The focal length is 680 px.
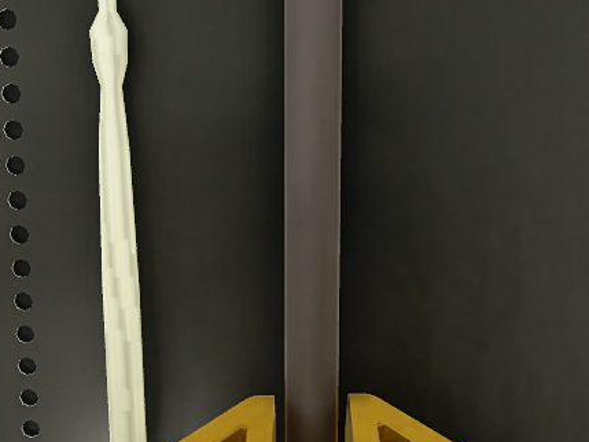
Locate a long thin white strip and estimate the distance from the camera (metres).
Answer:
(124,349), 0.116 metres

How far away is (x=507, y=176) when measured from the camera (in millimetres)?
113

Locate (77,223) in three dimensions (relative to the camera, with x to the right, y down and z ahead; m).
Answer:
(-0.037, 0.000, 0.116)

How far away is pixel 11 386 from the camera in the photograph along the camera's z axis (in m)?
0.121

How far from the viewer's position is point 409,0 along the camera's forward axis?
4.26 inches

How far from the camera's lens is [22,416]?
4.80 inches

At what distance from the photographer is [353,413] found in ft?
0.333

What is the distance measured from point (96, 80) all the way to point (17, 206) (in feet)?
0.086

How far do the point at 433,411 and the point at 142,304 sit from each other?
2.14 inches

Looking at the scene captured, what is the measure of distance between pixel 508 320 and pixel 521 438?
0.072 feet

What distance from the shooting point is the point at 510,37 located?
0.109 m

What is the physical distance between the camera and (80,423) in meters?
0.122

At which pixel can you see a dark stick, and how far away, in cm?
[306,431], 10.4 cm

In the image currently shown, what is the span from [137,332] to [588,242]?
7.8 cm

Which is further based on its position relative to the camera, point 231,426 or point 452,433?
point 452,433

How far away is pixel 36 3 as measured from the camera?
11.0 cm

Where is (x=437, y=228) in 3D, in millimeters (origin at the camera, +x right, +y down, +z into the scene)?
(24, 1, 114)
